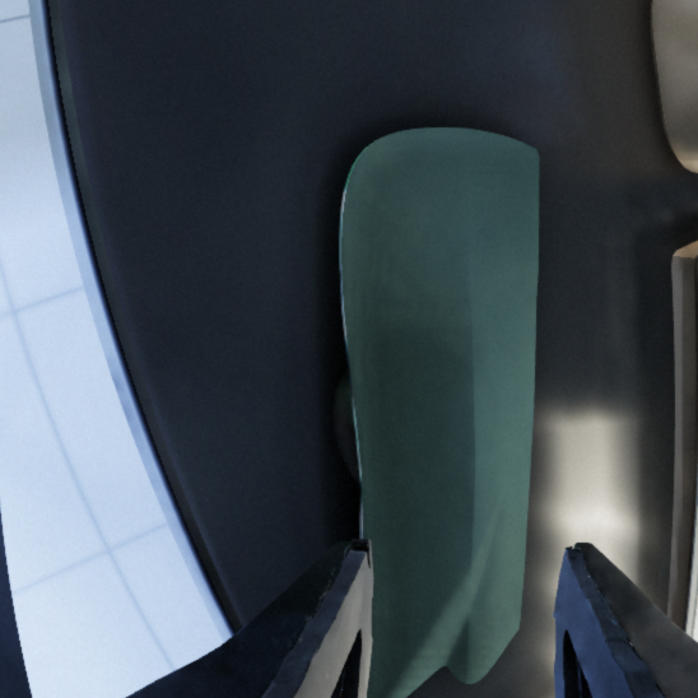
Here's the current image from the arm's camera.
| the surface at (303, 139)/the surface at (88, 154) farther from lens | the surface at (303, 139) |
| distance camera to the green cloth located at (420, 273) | 7 inches |
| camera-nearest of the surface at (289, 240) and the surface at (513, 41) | the surface at (289, 240) |
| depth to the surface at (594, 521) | 10 inches |
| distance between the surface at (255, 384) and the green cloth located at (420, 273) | 2 inches |
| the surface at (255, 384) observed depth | 6 inches |
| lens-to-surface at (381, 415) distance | 7 inches |
